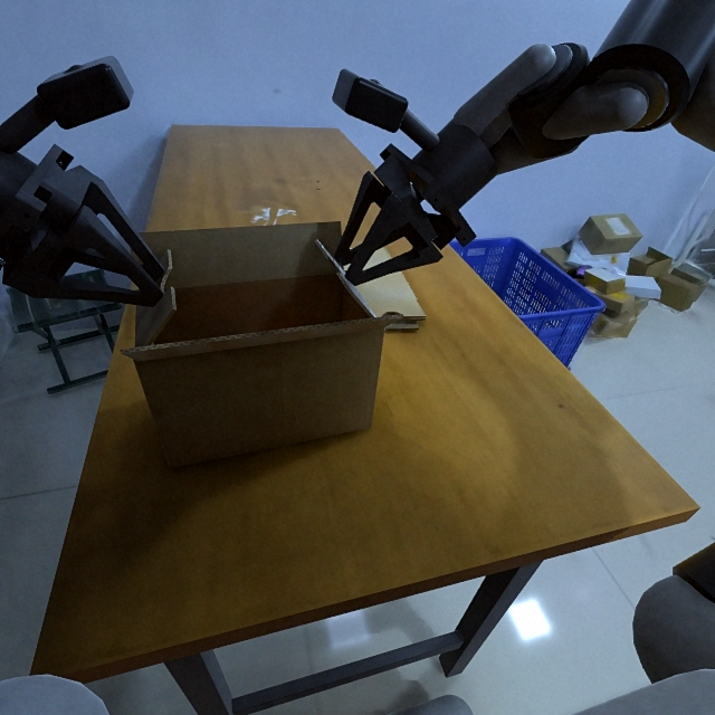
Need the closer of the dark green folding stool at x=40, y=316 and the parcel box at x=617, y=314 to the camera. Answer: The dark green folding stool
What is the direct line distance between the cardboard box at x=249, y=372 and the dark green folding stool at x=40, y=316? Answer in meters. Round it. Answer: About 1.32 m
distance camera the cardboard box at x=249, y=372
Answer in meters. Round it. Answer: About 0.36 m
The spot at x=353, y=380 is less than 0.2 m from camera, true? Write 1 for yes and 0 for no. Answer: 0
Need the closer of the spot at x=173, y=542 and the spot at x=525, y=105 to the camera. Answer: The spot at x=525, y=105
Camera-to-spot at x=375, y=330 range? Answer in meters. Round it. Answer: About 0.37 m
Depth to the spot at x=375, y=534, please. Answer in meters. Round it. Answer: About 0.36 m
